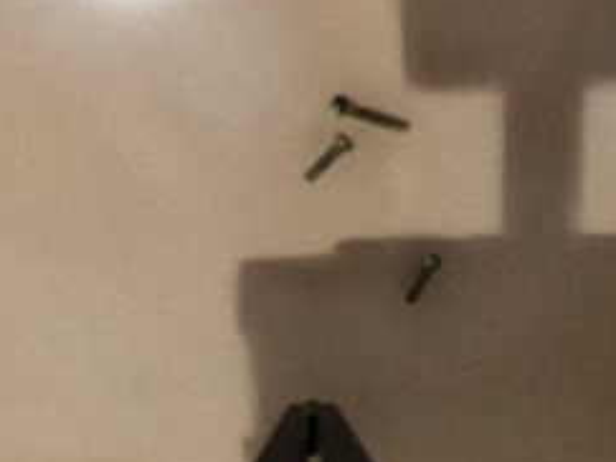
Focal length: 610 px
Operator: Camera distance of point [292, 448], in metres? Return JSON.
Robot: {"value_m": 0.088}
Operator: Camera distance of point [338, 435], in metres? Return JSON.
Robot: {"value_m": 0.092}
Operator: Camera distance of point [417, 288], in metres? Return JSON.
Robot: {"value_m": 0.126}
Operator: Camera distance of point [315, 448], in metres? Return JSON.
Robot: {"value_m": 0.109}
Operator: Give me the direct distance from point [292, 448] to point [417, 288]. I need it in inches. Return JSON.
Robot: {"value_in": 2.0}
